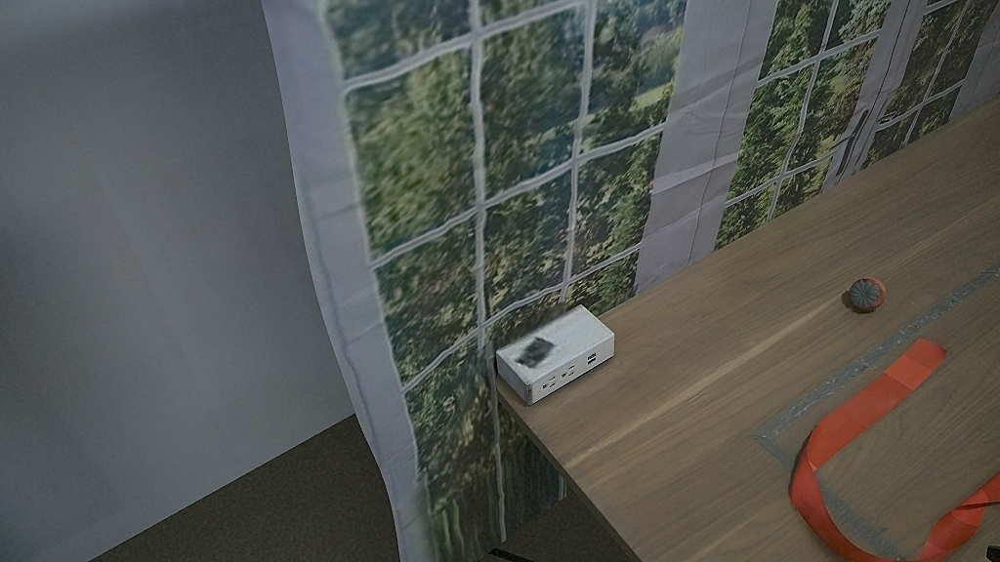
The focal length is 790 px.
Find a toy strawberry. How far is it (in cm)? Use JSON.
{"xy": [865, 291], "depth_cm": 106.6}
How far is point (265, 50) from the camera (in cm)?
141.8
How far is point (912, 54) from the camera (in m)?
1.165
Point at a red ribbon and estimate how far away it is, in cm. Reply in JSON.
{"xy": [840, 421], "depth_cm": 95.9}
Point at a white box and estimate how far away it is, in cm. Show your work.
Location: (542, 355)
Edge pixels: (507, 382), (604, 324)
Size in pixels = sqrt((604 - 507)^2 + (382 - 324)^2) = 113 px
Actual size: about 14.8 cm
Distance from the camera = focal length * actual size / size in pixels = 790 * 14.8 / 113 = 103.5 cm
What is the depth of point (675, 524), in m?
0.873
